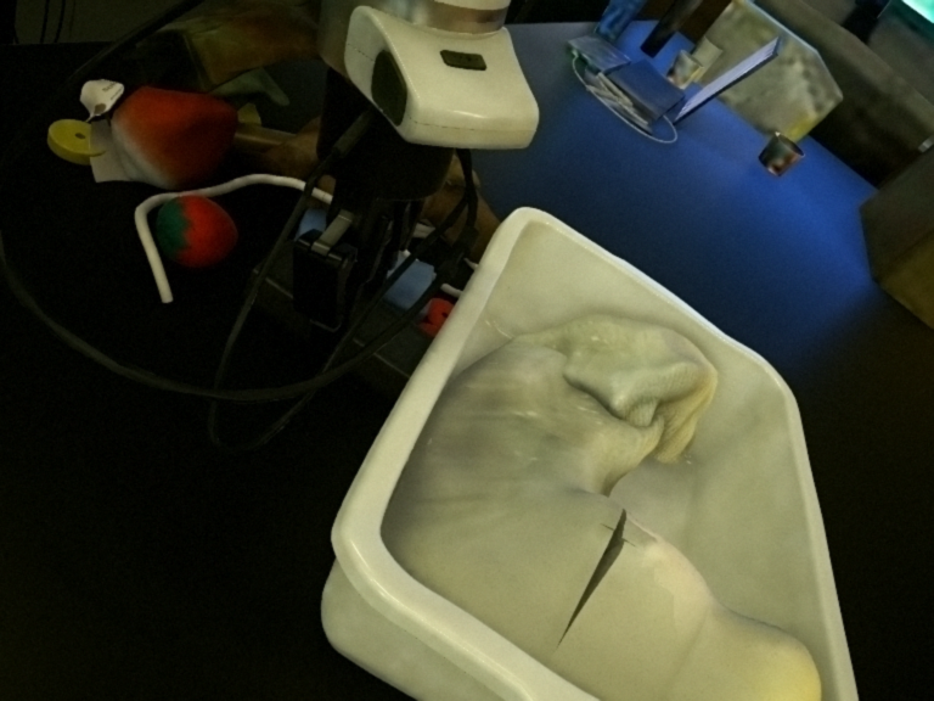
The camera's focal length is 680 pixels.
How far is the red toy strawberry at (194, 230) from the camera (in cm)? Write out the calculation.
True size ≈ 4.7 cm
Edges: (167, 258), (220, 205)
Size in pixels = √((220 − 167)² + (258 − 205)²) = 75 px
Distance from the camera = focal length × true size / size in pixels = 680 × 4.7 / 75 = 42.6 cm
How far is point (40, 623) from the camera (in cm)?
27.9
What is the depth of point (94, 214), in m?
0.44
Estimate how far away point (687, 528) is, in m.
0.51
